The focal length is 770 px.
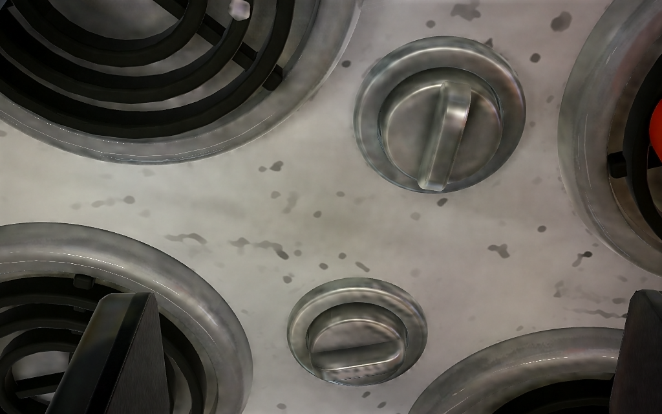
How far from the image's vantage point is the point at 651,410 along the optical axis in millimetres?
87

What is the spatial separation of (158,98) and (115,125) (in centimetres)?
1.7

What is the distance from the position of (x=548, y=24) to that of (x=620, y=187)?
0.061 meters

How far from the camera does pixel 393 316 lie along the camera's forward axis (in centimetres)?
28.2

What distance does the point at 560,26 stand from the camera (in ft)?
0.733

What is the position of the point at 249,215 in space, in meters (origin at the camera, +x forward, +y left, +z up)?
(0.263, 0.028, -0.003)

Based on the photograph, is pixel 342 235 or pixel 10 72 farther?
pixel 342 235

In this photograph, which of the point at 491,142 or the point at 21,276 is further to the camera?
the point at 21,276

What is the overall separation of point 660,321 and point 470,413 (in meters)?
0.237

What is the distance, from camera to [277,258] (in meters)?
0.274

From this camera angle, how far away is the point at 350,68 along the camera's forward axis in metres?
0.232

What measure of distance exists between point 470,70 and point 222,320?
0.128 m

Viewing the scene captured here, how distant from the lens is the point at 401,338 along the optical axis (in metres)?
0.279

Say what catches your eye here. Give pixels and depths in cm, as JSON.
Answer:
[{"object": "hob knob", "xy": [363, 331], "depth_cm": 27.7}]

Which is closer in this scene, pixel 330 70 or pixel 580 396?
pixel 330 70

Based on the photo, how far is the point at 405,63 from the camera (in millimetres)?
225

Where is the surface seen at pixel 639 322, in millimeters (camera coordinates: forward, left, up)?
(90, -36, -14)

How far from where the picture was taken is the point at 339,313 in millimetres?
277
